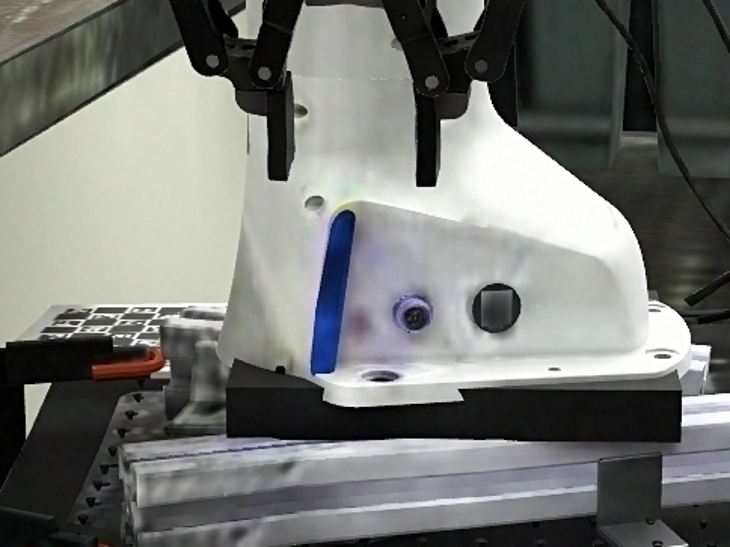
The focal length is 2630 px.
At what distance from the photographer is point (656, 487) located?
1.192 metres

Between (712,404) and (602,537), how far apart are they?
87 mm

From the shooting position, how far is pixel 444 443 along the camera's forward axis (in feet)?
3.841

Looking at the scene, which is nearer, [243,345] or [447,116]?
[447,116]

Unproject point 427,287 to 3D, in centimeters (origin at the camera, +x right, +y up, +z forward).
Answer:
(2.8, -0.6, 118.3)

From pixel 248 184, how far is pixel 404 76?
0.100 m

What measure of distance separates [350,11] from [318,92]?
0.131 ft

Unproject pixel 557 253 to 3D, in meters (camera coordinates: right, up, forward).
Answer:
(0.087, 0.009, 1.185)

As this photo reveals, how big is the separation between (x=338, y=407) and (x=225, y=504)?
6.6cm

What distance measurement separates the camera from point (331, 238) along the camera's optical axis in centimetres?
116.9

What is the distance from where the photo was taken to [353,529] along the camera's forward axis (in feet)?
3.834

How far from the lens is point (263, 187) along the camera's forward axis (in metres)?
1.205

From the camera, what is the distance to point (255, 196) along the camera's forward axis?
3.975 ft

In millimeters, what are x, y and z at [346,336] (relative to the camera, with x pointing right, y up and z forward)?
(-8, -28, 1184)

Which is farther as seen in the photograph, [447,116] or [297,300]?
[297,300]

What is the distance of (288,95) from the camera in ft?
3.207

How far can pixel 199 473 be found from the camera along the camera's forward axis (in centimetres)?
114.2

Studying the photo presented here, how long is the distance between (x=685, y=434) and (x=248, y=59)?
0.334m

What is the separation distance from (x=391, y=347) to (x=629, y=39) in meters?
0.493

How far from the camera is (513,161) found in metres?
1.198
